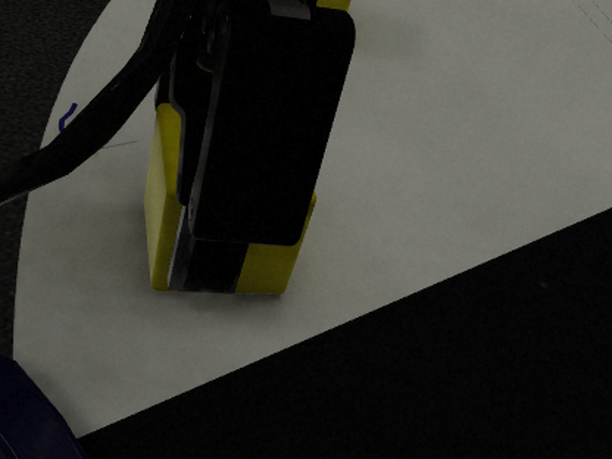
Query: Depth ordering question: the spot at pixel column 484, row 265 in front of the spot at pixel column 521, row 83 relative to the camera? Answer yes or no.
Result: yes
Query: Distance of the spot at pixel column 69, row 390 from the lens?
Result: 25.3 cm
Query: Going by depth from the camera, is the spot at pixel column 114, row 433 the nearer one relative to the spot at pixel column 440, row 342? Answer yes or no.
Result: yes
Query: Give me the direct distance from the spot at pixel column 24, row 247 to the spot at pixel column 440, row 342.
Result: 15.6 cm
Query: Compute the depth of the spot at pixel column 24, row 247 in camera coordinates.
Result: 29.2 cm
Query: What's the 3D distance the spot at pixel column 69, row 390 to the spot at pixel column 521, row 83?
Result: 31.7 cm
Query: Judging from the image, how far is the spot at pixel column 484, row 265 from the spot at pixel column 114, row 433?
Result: 17.1 cm
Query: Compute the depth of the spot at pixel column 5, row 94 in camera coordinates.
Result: 160.2 cm
